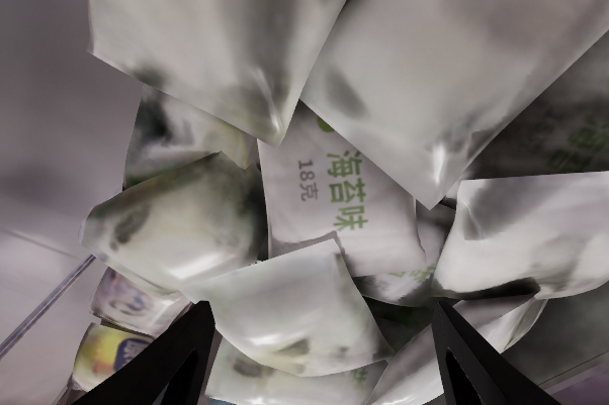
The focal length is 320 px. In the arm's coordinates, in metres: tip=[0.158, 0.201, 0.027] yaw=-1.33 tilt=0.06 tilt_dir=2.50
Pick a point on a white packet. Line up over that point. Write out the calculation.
White packet: at (541, 247)
Spot straight below the gripper: (328, 248)
Gap right in the image ≈ 0.077 m
Gap up in the image ≈ 0.022 m
Image right, in the arm's axes = (cos(yaw), sin(yaw)) = (cos(-1.33), sin(-1.33)) = (0.238, -0.971)
Image up, in the arm's axes = (-sin(yaw), cos(yaw)) = (0.971, 0.238)
Move = gap right × image right + gap up × image up = 0.077 × (0.238, -0.971) + 0.022 × (0.971, 0.238) = (0.040, -0.070) m
Target = tip + move = (0.158, 0.201) + (0.040, -0.070) = (0.198, 0.131) m
Distance to move = √(0.040² + (-0.070)²) = 0.081 m
Lined up already (within 0.02 m)? 0.081 ≥ 0.02, so no
